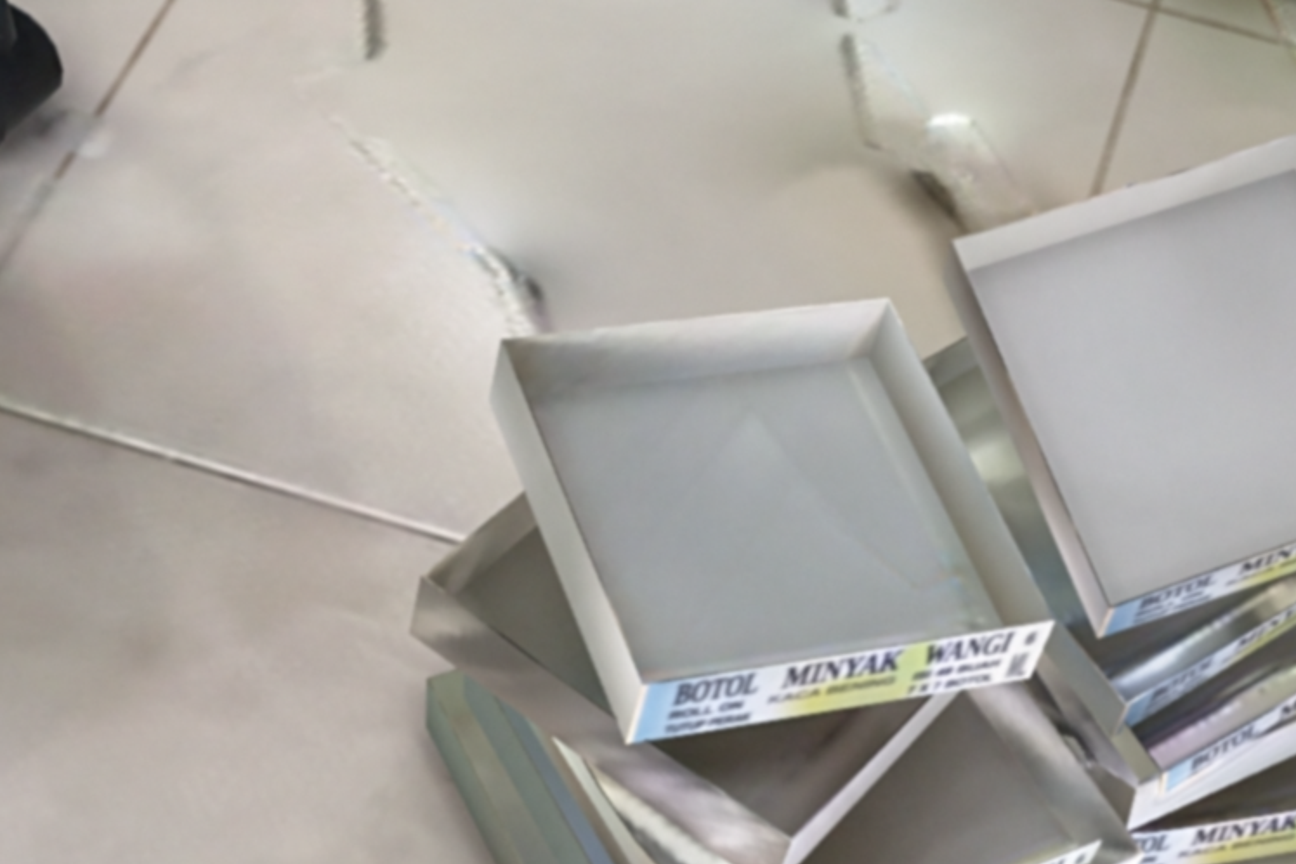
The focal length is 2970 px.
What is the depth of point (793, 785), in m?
0.954
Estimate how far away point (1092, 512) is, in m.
1.033
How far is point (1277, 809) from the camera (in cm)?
108.5
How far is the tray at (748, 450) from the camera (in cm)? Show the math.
Real span ≈ 14.9 cm
Edges: (546, 544), (978, 473)
Apparent span = sqrt((978 - 546)^2 + (544 - 473)^2) = 438 px
Depth = focal length * real span / apparent span = 2970 * 14.9 / 438 = 101.0 cm
